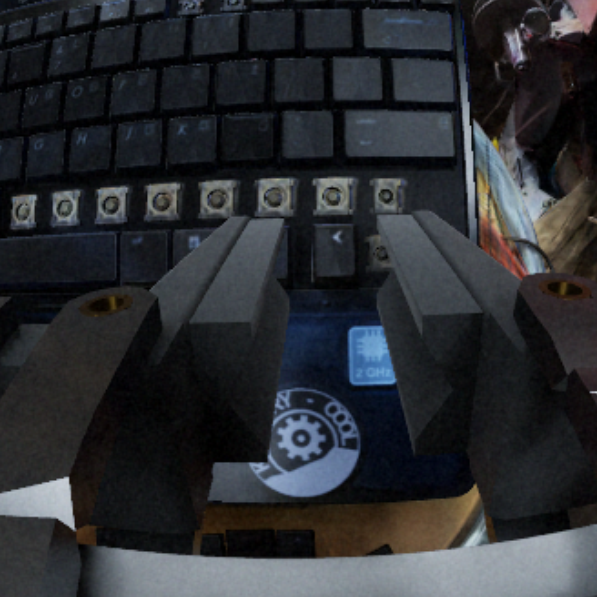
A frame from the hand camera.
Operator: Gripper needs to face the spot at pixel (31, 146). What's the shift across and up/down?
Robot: left by 104 millimeters / up by 29 millimeters
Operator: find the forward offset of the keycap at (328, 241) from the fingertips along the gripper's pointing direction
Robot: about 38 millimeters
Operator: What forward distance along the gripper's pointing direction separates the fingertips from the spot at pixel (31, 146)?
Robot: about 52 millimeters
